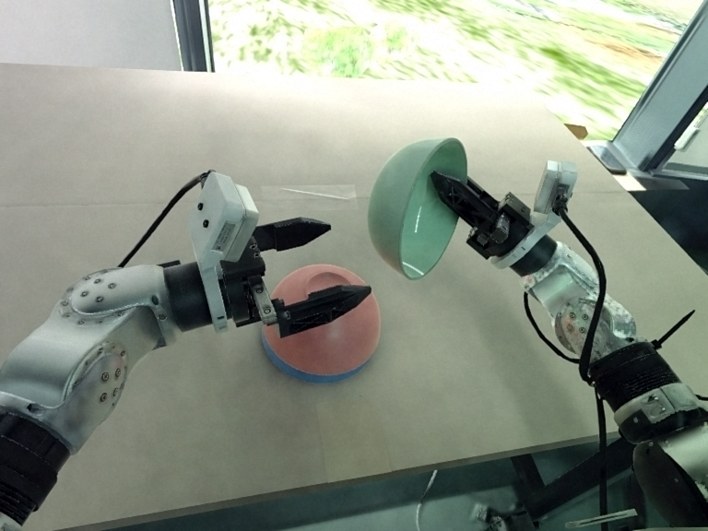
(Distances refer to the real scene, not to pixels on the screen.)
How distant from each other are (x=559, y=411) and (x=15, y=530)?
0.475 m

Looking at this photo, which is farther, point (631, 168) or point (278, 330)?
point (631, 168)

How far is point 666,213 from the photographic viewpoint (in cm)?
177.0

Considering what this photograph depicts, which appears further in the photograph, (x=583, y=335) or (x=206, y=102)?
(x=206, y=102)

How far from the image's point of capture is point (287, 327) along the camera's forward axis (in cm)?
30.8

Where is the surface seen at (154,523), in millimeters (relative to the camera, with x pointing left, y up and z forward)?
(461, -595, 1013)

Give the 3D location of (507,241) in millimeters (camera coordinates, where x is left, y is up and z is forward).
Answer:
(-149, 24, 426)

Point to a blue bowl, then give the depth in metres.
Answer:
(274, 356), 0.468 metres

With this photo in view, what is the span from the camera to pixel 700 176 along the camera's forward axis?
1732 millimetres

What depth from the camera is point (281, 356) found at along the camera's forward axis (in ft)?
1.486

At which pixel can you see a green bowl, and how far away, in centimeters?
[405, 229], 46.1 centimeters

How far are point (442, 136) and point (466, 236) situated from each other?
0.274 meters

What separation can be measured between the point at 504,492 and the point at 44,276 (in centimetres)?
116.5

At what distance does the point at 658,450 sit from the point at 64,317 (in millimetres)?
426

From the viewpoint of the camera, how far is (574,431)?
0.469m

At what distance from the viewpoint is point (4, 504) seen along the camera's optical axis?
212 mm

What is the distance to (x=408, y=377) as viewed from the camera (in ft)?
1.592

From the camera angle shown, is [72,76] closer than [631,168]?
Yes

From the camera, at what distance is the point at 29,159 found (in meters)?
0.638
